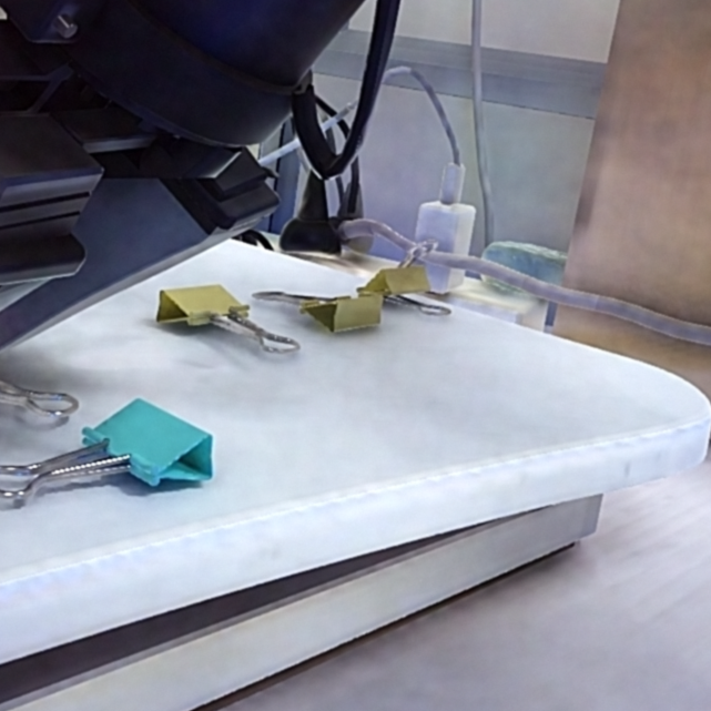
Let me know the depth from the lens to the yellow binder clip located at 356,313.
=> 400 mm
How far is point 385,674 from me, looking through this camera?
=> 310 mm
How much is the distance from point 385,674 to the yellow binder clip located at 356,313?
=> 132 mm
